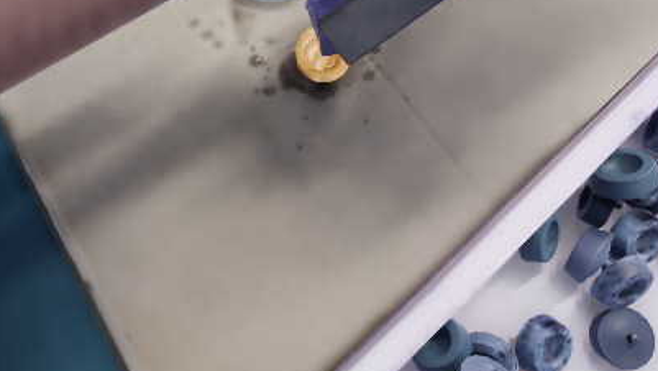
**Check whether the distance from the camera to the blue-grey disc at (614, 337) is below 0.12 metres.**
No

**Would you say point (240, 348) is behind point (527, 189), depth-wise, from the camera's view?**
Yes

**ok so point (506, 276) and point (289, 25), which one is further away from the camera in this shot**
Point (289, 25)

**distance camera point (196, 217)**
0.310 metres

**Less than 0.6 metres between the lens and point (230, 222)?**
Yes

**Camera-to-point (122, 145) range?**
0.319 metres

**Give me the direct distance from point (240, 348) to point (122, 145).**
0.133 metres

